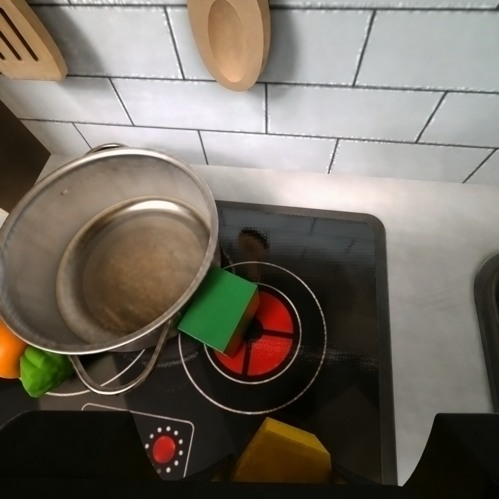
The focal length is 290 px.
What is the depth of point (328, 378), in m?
0.164
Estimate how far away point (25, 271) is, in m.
0.167
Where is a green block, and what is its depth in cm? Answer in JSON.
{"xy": [209, 324], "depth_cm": 14.4}
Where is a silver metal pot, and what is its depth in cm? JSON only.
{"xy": [140, 228], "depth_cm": 21.4}
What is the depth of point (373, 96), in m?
0.165
